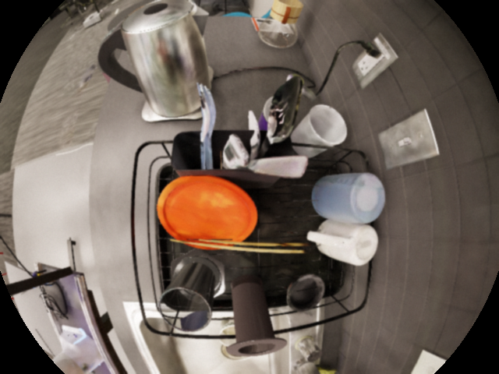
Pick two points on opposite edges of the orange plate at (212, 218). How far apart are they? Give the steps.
Actual span ≈ 15.0 cm
Edge pixels: (157, 203), (257, 215)
Span in the image = √((257 - 157)² + (215 - 203)²) = 101 px
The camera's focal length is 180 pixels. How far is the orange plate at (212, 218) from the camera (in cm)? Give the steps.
Distance = focal length · actual span / span in the image = 180 · 15.0 / 101 = 26.7 cm
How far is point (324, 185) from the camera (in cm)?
29.5
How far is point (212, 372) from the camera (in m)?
0.39
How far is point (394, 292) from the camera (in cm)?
21.6
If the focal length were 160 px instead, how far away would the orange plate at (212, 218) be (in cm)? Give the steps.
Distance = focal length · actual span / span in the image = 160 · 15.0 / 101 = 23.8 cm
